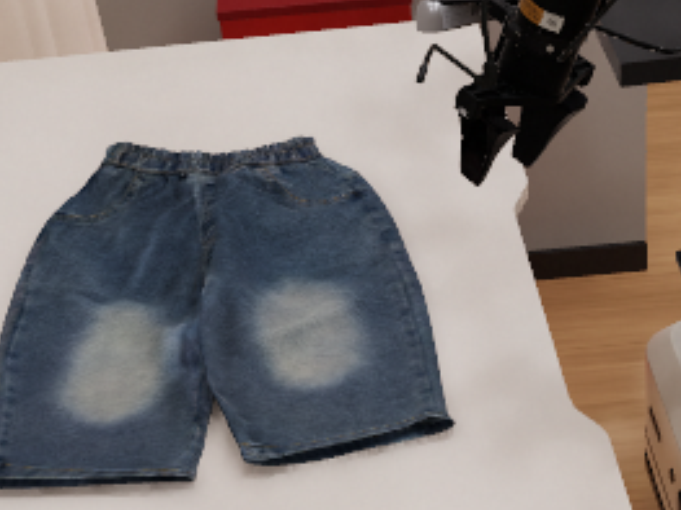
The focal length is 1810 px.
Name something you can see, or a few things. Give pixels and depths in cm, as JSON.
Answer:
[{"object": "blue denim shorts", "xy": [317, 273], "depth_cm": 174.9}]

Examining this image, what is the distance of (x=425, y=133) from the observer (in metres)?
1.969

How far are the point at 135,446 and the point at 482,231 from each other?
1.435 ft

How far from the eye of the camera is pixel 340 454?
60.14 inches

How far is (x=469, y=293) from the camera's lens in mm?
1710

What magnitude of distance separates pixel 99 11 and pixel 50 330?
1.113 m

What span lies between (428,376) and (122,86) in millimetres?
686

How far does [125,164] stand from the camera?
6.169 feet

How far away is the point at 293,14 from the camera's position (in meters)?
2.503

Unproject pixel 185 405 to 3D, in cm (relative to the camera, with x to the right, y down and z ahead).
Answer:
(-13.5, 13.0, 159.8)

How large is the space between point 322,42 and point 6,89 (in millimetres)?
375

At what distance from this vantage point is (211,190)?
184.8 centimetres

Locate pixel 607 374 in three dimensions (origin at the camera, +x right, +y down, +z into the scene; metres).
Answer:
(0.410, 0.183, 2.777)

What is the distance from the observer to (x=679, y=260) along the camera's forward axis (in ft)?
5.099

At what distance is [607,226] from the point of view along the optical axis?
295.7cm
